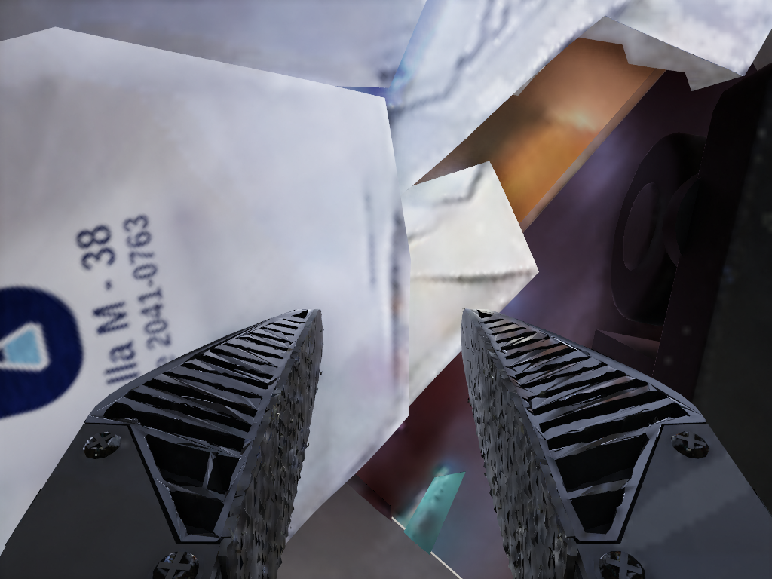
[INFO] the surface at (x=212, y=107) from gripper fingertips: 8 centimeters
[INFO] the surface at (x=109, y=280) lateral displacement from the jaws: left 8 centimeters
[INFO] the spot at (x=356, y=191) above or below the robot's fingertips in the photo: above
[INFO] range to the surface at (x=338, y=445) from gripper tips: 5 centimeters
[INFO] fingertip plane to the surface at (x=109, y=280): 3 centimeters
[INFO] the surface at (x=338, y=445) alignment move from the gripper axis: left 2 centimeters, down 5 centimeters
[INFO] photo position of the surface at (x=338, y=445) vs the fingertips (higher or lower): lower
